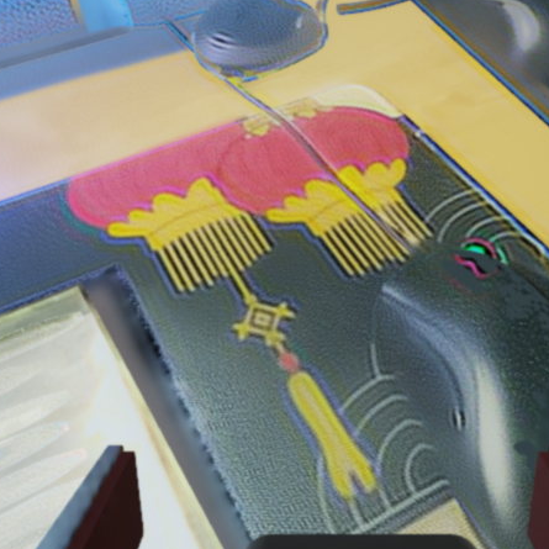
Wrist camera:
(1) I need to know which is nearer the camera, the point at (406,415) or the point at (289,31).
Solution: the point at (406,415)
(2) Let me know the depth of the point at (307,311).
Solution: 24 centimetres
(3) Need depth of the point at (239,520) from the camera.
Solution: 19 centimetres
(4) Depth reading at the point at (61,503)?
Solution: 19 centimetres
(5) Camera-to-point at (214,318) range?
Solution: 25 centimetres
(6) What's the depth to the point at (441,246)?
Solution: 26 centimetres
